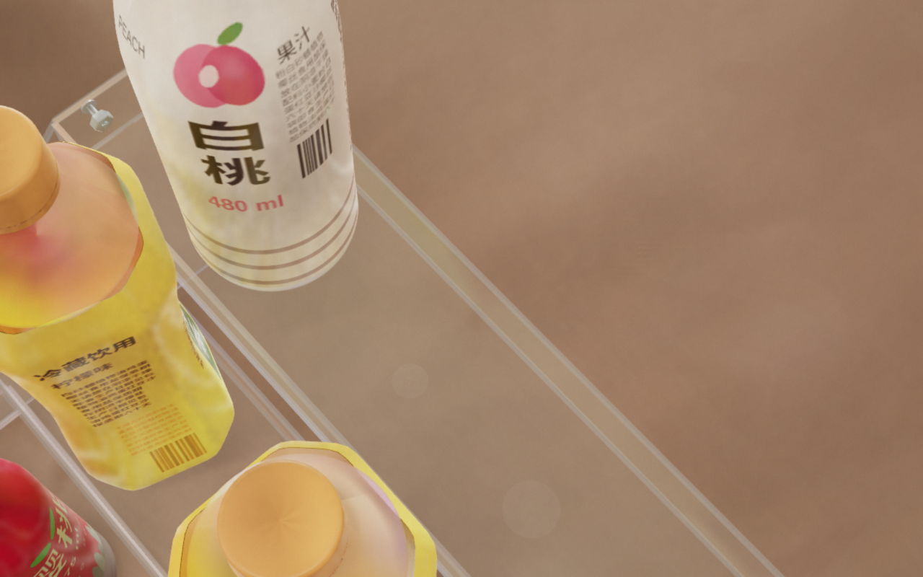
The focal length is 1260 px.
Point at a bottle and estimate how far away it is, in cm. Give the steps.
Location: (267, 197)
Opposite edges: (157, 149), (350, 131)
Size in pixels = sqrt((350 - 157)^2 + (149 - 131)^2) = 194 px
Physical size: about 5.8 cm
Distance from the camera = focal length * physical size / size in pixels = 1260 * 5.8 / 194 = 37.7 cm
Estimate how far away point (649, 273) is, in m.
0.636
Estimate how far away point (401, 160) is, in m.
0.655
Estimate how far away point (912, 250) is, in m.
0.646
